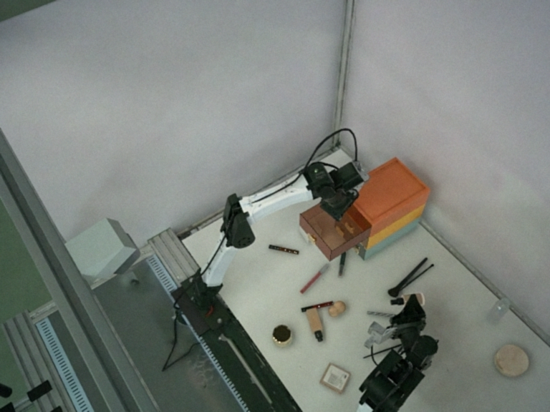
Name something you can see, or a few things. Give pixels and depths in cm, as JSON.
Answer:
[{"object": "beige foundation bottle", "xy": [314, 327], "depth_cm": 157.4}, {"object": "beige round disc", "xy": [517, 364], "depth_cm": 149.7}, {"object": "square palette", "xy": [335, 381], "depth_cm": 150.0}, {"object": "clear bottle", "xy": [492, 315], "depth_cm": 157.2}, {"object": "black powder brush", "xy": [394, 292], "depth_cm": 164.3}]

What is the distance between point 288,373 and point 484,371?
1.866 ft

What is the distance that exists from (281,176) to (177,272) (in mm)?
555

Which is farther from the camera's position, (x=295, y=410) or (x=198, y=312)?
(x=198, y=312)

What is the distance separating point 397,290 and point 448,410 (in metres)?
0.375

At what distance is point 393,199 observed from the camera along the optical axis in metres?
1.608

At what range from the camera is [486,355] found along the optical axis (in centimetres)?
154.5

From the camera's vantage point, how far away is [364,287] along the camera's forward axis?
168.1cm

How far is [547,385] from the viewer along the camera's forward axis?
1.492 metres

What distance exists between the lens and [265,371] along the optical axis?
5.030ft

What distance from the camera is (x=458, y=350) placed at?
155.6 cm

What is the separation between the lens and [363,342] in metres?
1.577

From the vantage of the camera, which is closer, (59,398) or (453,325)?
(59,398)

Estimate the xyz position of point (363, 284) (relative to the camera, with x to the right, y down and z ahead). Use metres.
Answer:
(0.286, 0.254, 1.688)

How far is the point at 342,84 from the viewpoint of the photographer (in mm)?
1798

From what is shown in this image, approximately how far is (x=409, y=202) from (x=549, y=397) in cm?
67.2

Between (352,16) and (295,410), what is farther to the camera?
(352,16)

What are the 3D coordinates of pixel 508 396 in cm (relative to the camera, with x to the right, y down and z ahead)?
(66.0, 54.0, 147.8)
